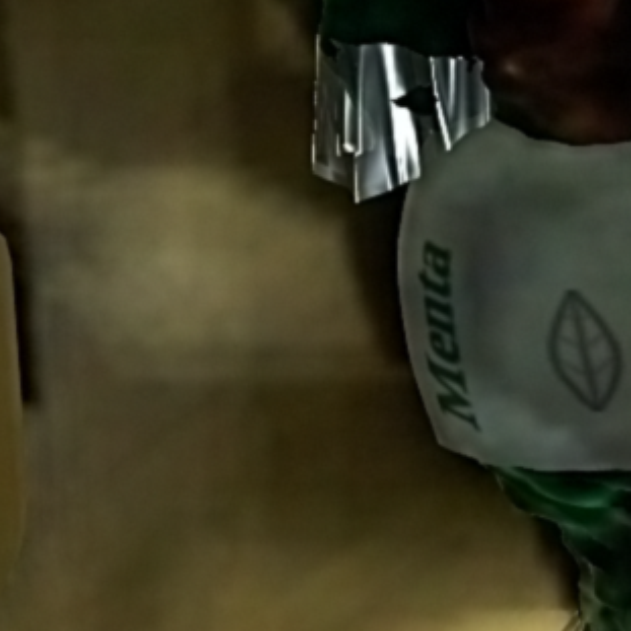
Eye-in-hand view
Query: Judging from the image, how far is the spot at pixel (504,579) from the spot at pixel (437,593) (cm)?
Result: Approx. 0.5 cm
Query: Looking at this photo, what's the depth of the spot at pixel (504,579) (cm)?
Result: Approx. 12.3 cm
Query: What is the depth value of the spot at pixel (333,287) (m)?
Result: Approx. 0.117 m
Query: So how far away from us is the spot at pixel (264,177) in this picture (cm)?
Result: Approx. 11.5 cm
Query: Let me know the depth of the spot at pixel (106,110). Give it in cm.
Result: Approx. 11.4 cm
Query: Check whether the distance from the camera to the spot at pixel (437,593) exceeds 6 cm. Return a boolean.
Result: True
